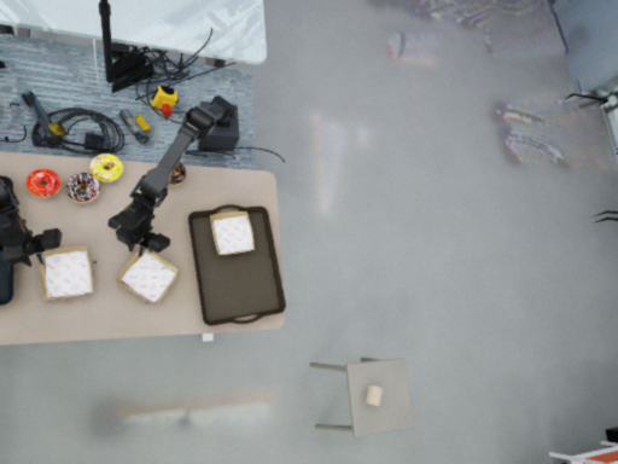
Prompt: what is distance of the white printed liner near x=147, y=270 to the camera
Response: About 4.7 ft

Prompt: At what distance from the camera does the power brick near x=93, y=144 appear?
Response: About 5.2 ft

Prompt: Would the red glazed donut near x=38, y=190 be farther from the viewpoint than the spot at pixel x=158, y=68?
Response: No

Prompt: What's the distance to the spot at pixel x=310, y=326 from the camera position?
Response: About 8.3 ft

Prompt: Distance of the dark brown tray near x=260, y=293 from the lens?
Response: About 5.1 ft

